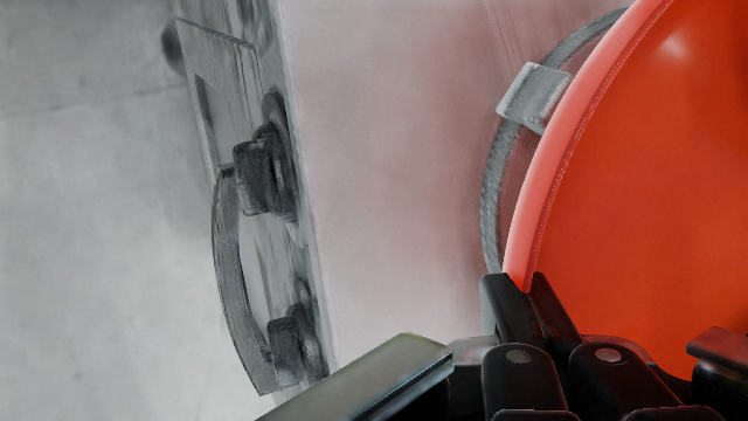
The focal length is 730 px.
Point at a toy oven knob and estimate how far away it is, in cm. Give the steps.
Position in the image: (257, 174)
Edges: (257, 128), (269, 211)
Size in the image = √((269 - 257)² + (211 - 128)²) = 84 px
True size ≈ 3.3 cm
Depth = focal length × true size / size in the image = 730 × 3.3 / 84 = 28.7 cm
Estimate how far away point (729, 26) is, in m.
0.18
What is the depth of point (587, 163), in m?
0.17
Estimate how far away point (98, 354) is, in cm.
67.6
